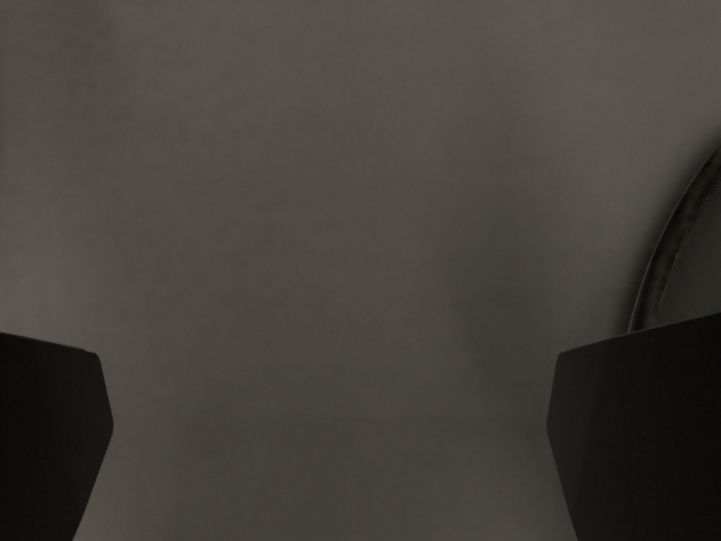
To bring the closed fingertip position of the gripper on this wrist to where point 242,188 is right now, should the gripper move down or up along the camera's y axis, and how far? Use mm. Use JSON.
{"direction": "up", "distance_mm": 33}

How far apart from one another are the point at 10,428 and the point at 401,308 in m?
0.121

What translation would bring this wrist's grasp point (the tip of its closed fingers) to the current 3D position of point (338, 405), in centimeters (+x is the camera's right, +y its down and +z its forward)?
(-0.1, 1.6, 8.3)

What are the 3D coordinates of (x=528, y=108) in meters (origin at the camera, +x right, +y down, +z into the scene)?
(0.041, -0.039, 0.200)

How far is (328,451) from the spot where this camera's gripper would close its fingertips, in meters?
0.084

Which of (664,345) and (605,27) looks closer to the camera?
(664,345)

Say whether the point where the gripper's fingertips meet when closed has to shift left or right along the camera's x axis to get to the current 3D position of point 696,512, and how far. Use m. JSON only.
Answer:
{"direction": "right", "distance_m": 0.027}

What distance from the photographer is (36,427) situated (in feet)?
0.246

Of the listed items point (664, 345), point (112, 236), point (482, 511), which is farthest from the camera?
point (112, 236)

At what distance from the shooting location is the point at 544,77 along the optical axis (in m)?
0.202

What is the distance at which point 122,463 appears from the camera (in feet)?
0.572

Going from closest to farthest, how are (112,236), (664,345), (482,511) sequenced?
(664,345)
(482,511)
(112,236)

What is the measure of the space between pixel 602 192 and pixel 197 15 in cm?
11.1

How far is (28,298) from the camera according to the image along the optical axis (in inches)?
7.34

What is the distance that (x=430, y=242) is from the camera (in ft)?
0.620

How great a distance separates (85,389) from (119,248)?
4.22 inches

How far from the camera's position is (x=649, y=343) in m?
0.064

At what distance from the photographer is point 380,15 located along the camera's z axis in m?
0.209

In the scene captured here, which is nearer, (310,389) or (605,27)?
(310,389)

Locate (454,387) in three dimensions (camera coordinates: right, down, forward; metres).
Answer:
(0.021, 0.025, 0.178)

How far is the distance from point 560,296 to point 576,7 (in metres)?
0.078

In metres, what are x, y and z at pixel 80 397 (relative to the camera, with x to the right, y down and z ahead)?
(-0.029, 0.013, 0.086)

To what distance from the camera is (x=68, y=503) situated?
0.083 meters

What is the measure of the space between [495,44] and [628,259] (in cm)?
6.4

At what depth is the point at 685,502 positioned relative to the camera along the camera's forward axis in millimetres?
59

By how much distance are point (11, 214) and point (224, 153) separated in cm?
5.2

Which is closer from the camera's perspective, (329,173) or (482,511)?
(482,511)
